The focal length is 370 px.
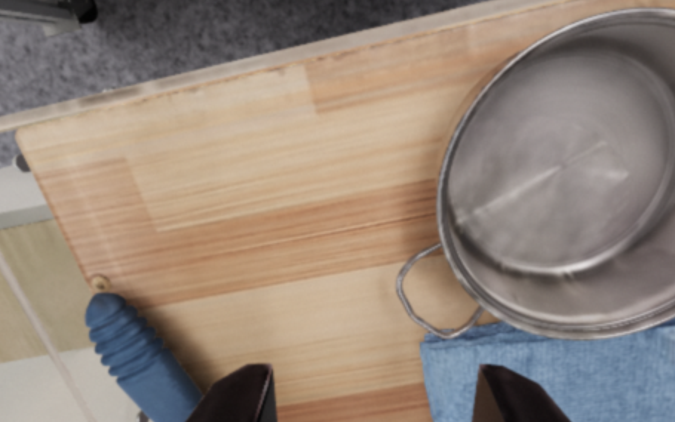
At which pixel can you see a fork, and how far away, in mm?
(129,348), 152 mm

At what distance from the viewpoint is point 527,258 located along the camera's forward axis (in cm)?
14.1

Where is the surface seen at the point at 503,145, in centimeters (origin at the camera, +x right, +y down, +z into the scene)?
(5.8, -2.3, 12.5)

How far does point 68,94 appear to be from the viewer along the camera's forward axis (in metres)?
0.665

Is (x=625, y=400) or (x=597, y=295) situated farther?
(x=625, y=400)

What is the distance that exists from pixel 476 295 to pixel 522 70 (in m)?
0.074

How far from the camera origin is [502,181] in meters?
0.130

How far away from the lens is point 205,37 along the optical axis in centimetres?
61.2

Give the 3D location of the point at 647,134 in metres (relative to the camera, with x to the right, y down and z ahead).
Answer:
(0.107, -0.027, 0.120)

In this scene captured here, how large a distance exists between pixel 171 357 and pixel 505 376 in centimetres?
13.1

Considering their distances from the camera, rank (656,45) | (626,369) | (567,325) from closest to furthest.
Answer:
(656,45)
(567,325)
(626,369)

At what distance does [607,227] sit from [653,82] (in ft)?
0.173

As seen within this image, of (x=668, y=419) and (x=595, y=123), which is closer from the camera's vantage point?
(x=595, y=123)

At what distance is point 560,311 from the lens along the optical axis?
0.125 m

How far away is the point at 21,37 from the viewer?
63.4cm

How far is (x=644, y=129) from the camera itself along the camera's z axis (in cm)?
11.9

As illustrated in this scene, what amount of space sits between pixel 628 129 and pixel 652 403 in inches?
4.77

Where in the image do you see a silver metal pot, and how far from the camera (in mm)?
(551,227), 135 mm

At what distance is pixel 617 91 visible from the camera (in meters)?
0.115
